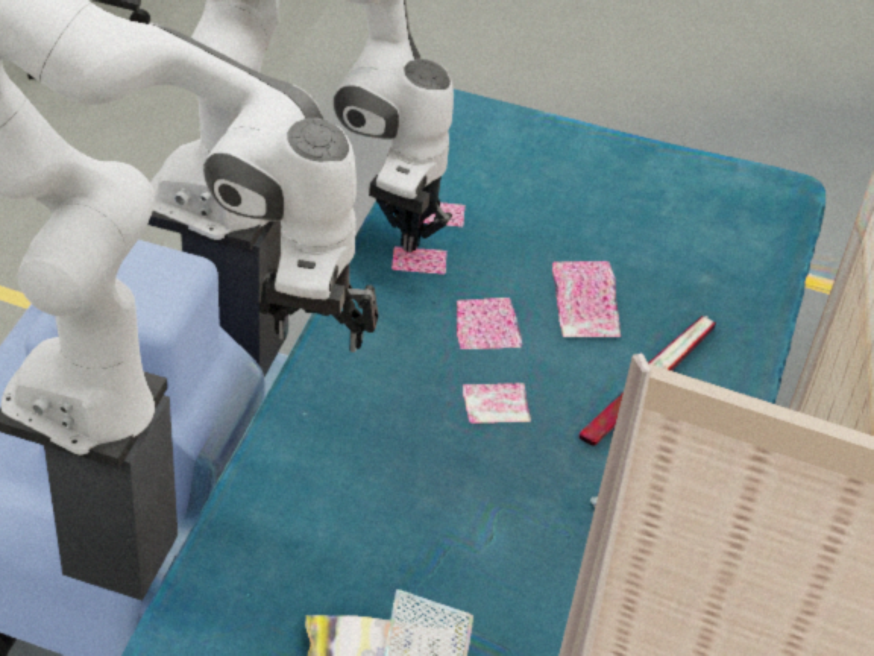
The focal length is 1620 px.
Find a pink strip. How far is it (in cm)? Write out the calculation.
Location: (498, 313)
Edges: (456, 324), (517, 322)
Size in pixels = sqrt((517 - 456)^2 + (324 - 322)^2) = 61 px
Actual size: about 9.5 cm
Depth = focal length * actual size / size in pixels = 1620 * 9.5 / 61 = 252.3 cm
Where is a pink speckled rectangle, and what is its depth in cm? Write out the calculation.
Location: (583, 272)
Edges: (554, 279), (614, 277)
Size in pixels = sqrt((614 - 554)^2 + (279 - 277)^2) = 60 px
Actual size: about 9.8 cm
Depth = focal length * actual size / size in pixels = 1620 * 9.8 / 60 = 264.6 cm
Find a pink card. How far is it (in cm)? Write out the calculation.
Location: (416, 257)
Edges: (393, 258), (445, 262)
Size in pixels = sqrt((445 - 393)^2 + (262 - 258)^2) = 52 px
Actual size: about 8.5 cm
Depth = focal length * actual size / size in pixels = 1620 * 8.5 / 52 = 264.8 cm
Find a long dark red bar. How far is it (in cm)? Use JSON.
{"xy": [672, 350], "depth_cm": 246.6}
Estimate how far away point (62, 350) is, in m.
2.241
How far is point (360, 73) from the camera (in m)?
2.433
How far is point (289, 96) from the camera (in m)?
1.915
